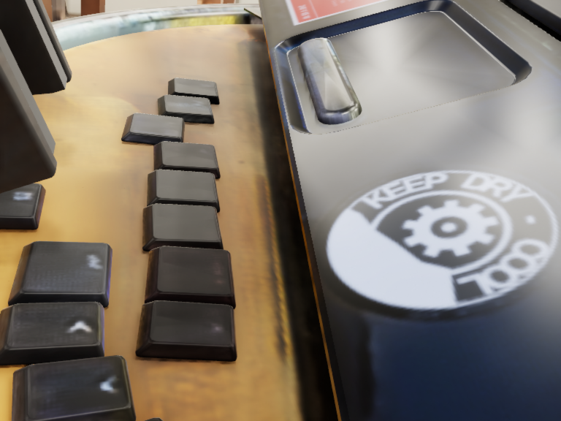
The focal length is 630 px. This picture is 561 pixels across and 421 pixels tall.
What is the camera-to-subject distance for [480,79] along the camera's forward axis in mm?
149

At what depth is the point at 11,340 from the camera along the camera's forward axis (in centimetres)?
10.4

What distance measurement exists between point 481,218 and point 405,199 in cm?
1.4

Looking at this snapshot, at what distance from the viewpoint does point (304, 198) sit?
120 mm

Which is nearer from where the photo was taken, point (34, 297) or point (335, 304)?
point (335, 304)

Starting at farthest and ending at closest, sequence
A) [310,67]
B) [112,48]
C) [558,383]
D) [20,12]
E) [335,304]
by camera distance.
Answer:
[112,48]
[310,67]
[20,12]
[335,304]
[558,383]

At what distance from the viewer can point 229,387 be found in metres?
0.107

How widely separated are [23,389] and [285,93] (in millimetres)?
100

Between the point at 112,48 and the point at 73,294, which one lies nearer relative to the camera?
the point at 73,294

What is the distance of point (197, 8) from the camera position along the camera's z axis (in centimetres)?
30.5

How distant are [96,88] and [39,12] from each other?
72 millimetres

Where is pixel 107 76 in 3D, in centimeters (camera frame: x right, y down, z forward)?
(-6.2, -4.8, 22.6)

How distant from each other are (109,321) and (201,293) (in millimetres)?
18

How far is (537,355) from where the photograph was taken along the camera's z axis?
77mm

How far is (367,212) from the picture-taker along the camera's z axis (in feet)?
0.365

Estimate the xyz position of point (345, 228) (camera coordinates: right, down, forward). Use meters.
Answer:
(0.011, 0.003, 0.109)

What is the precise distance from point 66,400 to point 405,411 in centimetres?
5.2

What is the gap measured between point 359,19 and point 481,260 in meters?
0.127

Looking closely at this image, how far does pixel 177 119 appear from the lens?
195mm

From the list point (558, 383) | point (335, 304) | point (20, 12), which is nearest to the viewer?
point (558, 383)

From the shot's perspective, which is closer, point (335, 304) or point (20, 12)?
point (335, 304)

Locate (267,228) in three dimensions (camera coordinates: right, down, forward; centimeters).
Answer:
(-0.3, 0.4, 15.3)

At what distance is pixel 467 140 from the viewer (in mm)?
123
